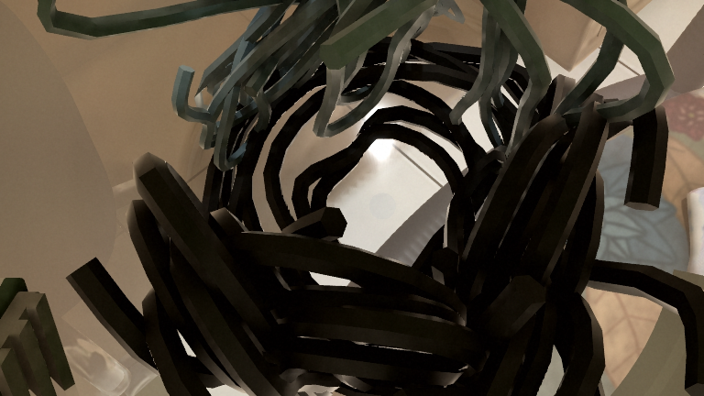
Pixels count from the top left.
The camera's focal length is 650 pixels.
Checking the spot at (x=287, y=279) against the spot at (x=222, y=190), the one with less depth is the spot at (x=287, y=279).
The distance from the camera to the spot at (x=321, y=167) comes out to 0.134 m.
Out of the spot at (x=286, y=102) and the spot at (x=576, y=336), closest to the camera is the spot at (x=576, y=336).
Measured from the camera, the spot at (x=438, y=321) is 0.065 m away.
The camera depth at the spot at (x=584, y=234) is 0.080 m.
